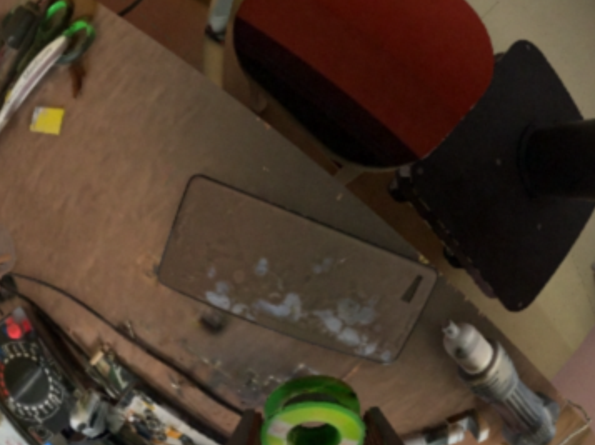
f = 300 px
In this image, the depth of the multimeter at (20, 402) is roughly 0.13 meters.
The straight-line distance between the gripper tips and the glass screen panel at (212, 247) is 0.11 meters.
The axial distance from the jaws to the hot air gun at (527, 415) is 0.04 meters.
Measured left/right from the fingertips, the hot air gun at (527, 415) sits 0.18 meters right.
